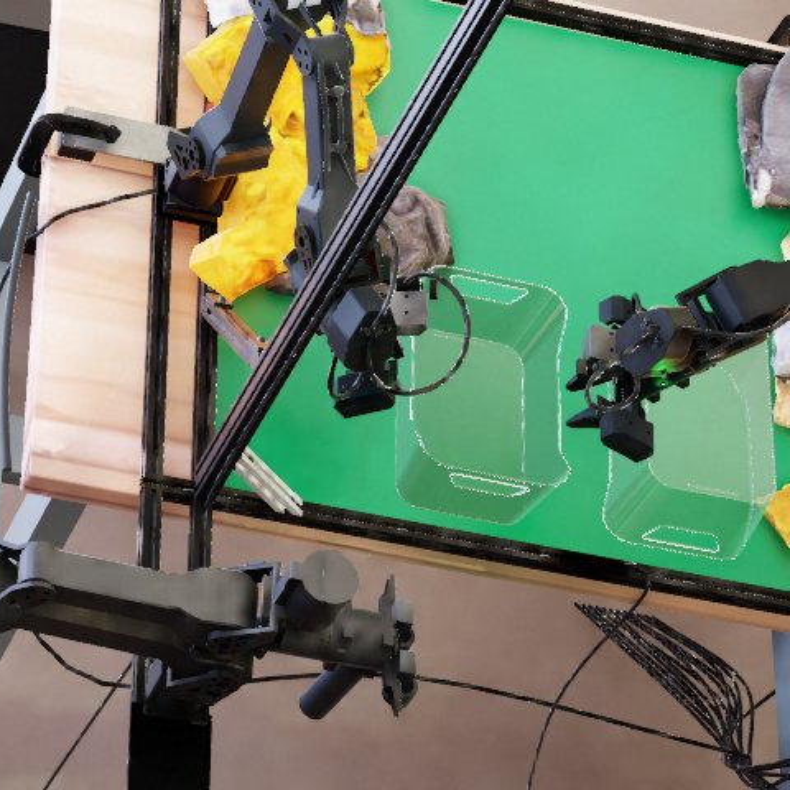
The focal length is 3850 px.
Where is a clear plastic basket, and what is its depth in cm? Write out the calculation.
Pixel: (494, 407)
Opposite edges: (482, 273), (482, 521)
Size in the image = 521 - 273 = 248 px
Real size ≈ 27.0 cm
Depth = focal length * real size / size in the image = 3850 * 27.0 / 248 = 419.2 cm
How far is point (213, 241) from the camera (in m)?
4.091
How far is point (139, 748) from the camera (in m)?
3.783
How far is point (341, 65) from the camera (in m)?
3.805
